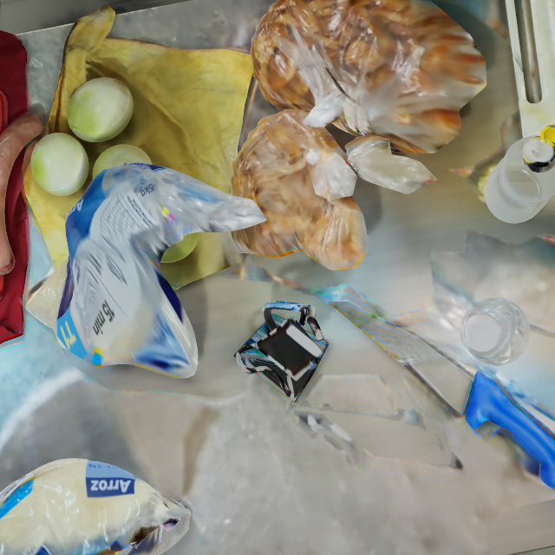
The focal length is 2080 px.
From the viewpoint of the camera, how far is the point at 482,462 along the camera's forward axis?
8.222 ft

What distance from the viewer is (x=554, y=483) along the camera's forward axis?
2.488 meters

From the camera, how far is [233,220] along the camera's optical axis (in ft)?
7.476

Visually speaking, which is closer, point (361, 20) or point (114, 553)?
point (114, 553)

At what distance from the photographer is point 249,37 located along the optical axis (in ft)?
8.385

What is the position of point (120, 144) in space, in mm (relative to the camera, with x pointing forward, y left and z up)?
(2536, 190, 162)

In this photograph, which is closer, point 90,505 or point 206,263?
point 90,505

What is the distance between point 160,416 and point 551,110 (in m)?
0.602

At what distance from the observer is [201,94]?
2.544 metres

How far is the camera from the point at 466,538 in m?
2.497

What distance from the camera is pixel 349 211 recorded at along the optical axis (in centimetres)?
243.2

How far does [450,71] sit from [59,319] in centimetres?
54.9

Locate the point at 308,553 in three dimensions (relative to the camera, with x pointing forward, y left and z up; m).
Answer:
(2.495, -0.037, -0.331)

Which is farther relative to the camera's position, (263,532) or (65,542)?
(263,532)

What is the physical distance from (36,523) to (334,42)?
68.0cm

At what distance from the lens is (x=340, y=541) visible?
98.27 inches

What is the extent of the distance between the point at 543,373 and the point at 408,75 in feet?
1.296
